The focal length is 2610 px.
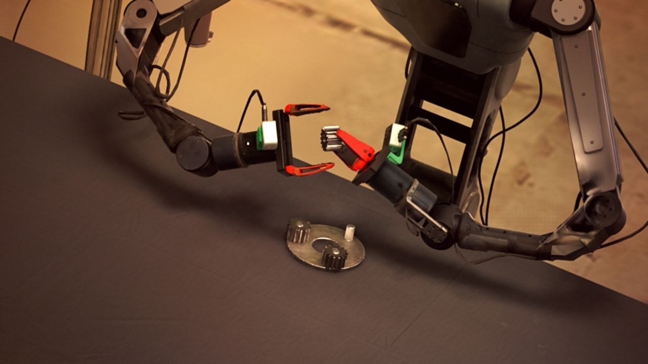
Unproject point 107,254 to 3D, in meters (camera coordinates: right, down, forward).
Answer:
(-0.364, 0.122, 4.388)

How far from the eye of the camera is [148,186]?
15.077ft

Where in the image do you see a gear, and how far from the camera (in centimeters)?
[327,255], 444.7 centimeters

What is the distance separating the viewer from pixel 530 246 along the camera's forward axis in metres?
4.402

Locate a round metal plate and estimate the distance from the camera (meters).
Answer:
[305,253], 4.484 meters

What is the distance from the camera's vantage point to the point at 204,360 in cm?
417.8

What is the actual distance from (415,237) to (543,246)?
0.297 metres

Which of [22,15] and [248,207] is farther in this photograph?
[22,15]

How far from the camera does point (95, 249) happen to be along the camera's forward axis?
4395mm

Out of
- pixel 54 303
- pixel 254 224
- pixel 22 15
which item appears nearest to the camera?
pixel 54 303

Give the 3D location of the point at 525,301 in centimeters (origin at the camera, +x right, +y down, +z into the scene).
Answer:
(34.7, 20.6, 449.2)

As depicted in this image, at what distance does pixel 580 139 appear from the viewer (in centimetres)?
440.7

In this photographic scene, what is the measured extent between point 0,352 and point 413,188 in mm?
785

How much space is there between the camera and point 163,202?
4.557 metres

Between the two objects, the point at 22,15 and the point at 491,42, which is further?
the point at 22,15

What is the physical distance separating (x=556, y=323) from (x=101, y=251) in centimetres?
78.1

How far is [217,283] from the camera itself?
4.371 metres

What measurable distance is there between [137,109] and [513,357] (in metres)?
0.917

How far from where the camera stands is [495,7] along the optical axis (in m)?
4.485
